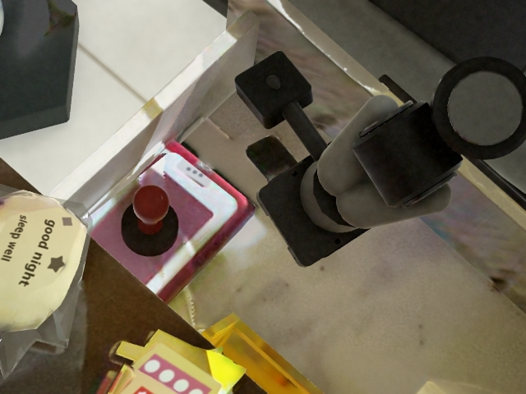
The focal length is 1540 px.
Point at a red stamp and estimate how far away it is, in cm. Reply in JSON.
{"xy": [141, 235], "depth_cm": 116.8}
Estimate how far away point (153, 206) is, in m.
1.121
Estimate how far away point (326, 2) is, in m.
1.430
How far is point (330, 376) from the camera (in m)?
1.191
